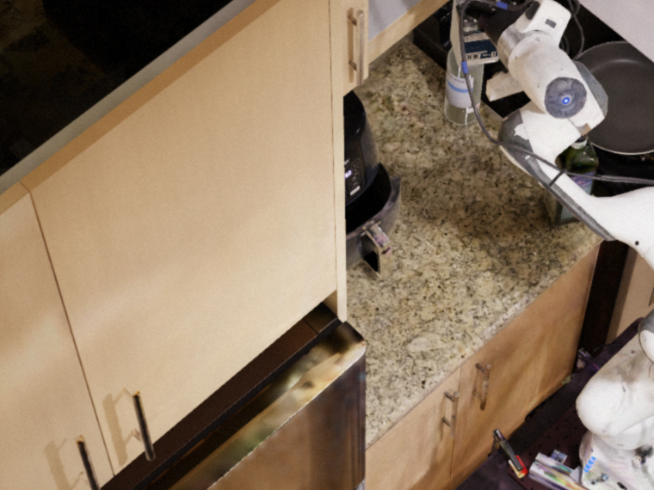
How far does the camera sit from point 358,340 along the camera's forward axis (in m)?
2.81

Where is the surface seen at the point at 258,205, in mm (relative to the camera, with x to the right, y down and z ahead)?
(-86, -50, 2407)

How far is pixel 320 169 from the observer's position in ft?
8.11

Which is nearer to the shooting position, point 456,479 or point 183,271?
point 183,271

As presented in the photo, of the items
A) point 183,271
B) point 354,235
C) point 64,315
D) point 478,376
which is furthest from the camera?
point 478,376

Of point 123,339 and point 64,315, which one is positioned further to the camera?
point 123,339

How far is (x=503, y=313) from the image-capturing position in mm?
3741

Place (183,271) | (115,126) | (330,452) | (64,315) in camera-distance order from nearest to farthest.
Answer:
(115,126), (64,315), (183,271), (330,452)

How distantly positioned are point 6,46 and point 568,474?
1.38 metres

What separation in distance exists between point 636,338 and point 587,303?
0.88 metres

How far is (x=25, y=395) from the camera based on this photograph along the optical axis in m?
2.29

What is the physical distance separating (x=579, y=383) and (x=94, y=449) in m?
1.49

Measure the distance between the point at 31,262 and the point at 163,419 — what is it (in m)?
0.61

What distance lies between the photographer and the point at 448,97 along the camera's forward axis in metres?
3.89

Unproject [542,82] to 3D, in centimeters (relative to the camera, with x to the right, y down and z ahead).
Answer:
(33.1, -25.0, 293.0)

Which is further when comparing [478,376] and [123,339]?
[478,376]

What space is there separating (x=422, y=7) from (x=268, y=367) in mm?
835

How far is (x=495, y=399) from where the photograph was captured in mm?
4199

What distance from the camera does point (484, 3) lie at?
317.3cm

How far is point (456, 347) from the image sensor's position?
145.86 inches

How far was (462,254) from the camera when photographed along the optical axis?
12.486 feet

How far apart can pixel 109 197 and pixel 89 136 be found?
0.12m

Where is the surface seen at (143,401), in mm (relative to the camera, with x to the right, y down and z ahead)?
(-246, 209, 2553)
